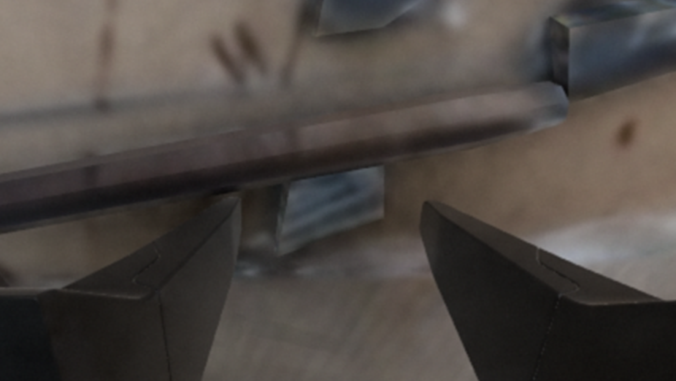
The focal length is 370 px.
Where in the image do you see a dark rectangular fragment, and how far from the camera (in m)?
[583, 72], 0.099 m

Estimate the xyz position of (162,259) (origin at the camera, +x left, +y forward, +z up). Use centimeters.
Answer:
(3.3, 6.7, -1.2)

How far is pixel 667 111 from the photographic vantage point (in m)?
0.12

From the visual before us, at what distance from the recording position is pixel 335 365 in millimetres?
170

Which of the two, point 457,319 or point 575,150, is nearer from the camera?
point 457,319

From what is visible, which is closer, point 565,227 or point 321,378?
point 565,227

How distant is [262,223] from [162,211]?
34 mm

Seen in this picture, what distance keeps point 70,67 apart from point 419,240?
0.396 feet

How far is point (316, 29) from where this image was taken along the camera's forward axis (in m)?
0.09

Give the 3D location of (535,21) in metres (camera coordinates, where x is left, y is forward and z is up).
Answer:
(-0.049, 0.097, 0.045)

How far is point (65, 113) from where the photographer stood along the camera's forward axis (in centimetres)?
9.8

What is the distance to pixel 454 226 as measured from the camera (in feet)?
0.31

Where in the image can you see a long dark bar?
[503, 105]

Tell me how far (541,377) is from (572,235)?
0.08 m

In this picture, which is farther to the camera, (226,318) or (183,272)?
(226,318)

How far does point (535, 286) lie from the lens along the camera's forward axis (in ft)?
0.23

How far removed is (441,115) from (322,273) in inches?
2.95

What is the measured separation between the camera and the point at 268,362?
16.6cm

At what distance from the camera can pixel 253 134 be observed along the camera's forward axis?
9.1 cm
